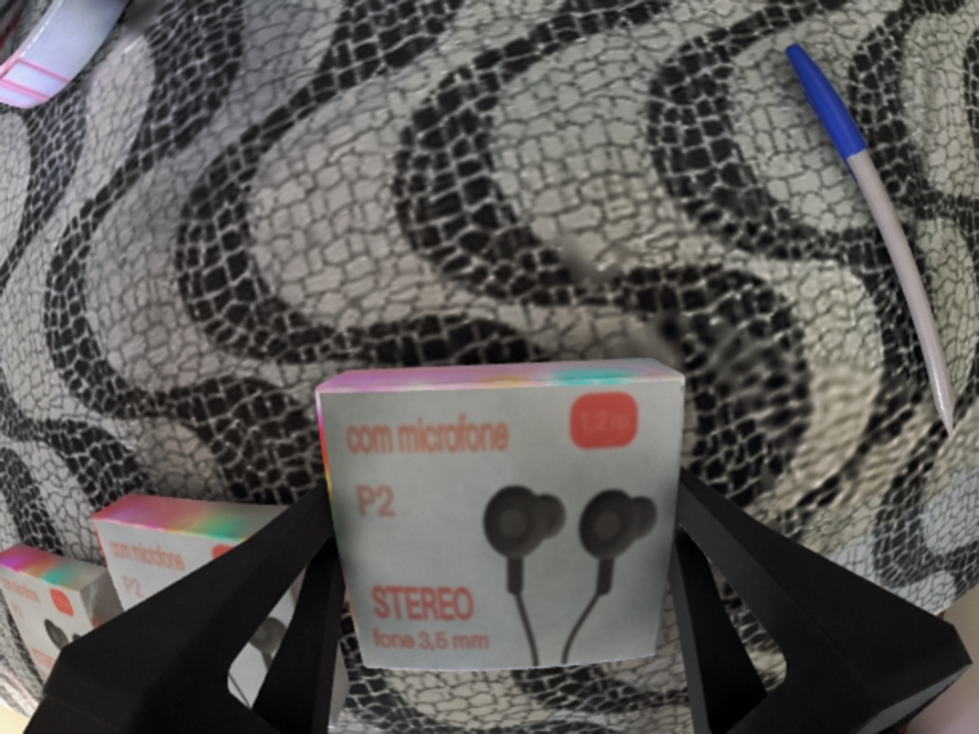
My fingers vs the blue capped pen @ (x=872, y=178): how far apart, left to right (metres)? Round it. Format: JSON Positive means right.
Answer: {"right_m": 0.11}
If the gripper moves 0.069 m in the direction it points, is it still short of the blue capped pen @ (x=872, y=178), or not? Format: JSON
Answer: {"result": false}
